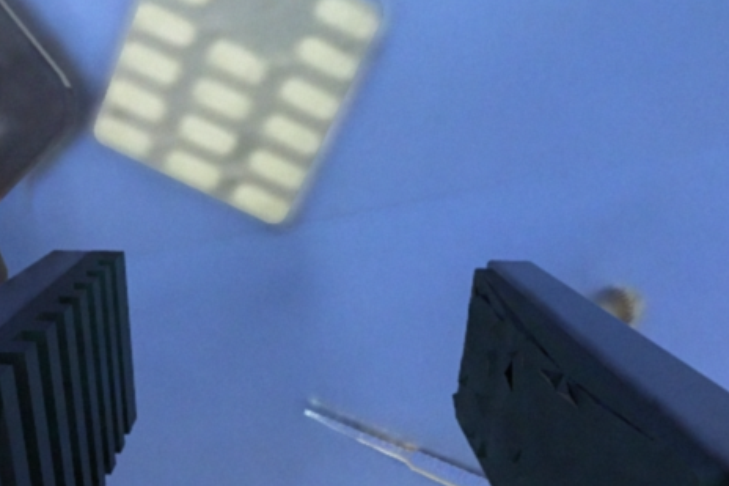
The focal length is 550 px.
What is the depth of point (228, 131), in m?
0.112
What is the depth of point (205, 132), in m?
0.112
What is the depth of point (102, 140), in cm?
11.4
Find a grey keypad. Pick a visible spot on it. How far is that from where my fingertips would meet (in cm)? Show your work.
Where the fingertips would meet: pixel (295, 341), depth ≈ 7.4 cm
Grey keypad: pixel (234, 125), depth ≈ 11.1 cm
Ahead = object depth − fingertip depth = 11.1 − 7.4 = 3.7 cm
Right of the fingertips ≈ -1.3 cm
Down from the fingertips ≈ -3.9 cm
Straight-line distance = √(ahead² + right² + down²) = √(3.7² + (-1.3)² + (-3.9)²) = 5.5 cm
